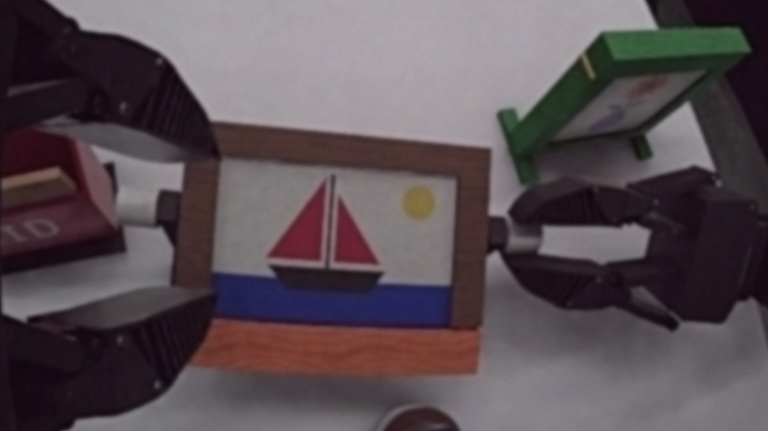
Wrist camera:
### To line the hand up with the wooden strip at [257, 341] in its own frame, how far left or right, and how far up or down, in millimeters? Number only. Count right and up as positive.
-11, -58

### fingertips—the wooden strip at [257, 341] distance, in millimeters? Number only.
104

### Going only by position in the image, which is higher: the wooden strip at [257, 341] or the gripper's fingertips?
the gripper's fingertips

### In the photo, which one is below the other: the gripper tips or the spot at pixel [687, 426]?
the spot at pixel [687, 426]

